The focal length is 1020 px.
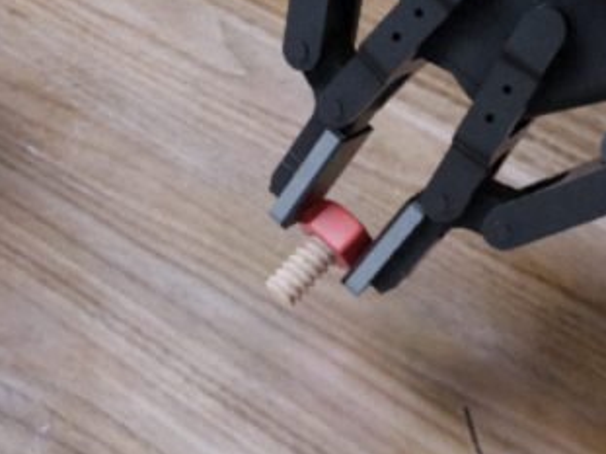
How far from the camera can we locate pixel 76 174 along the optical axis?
442mm

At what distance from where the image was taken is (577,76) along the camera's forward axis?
256 millimetres

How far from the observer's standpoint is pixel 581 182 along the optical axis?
263 mm

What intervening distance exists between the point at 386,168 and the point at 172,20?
13.6cm

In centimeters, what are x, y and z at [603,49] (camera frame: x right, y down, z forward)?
(7.5, -4.5, 25.2)

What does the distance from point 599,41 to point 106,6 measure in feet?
1.015

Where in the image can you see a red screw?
(338, 236)

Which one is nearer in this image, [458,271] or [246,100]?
[458,271]

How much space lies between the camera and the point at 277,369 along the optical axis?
0.387 m

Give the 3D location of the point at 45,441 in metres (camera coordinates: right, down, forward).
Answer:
(-0.092, 0.077, 0.372)

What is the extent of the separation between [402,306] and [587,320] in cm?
7.3

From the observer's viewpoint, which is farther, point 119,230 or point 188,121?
point 188,121

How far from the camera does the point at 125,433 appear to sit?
1.223 ft

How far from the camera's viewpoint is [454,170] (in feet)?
0.913

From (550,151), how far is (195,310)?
0.172 metres

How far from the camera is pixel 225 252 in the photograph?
1.371 feet

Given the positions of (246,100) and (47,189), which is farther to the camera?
(246,100)

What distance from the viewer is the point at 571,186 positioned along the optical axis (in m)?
0.264
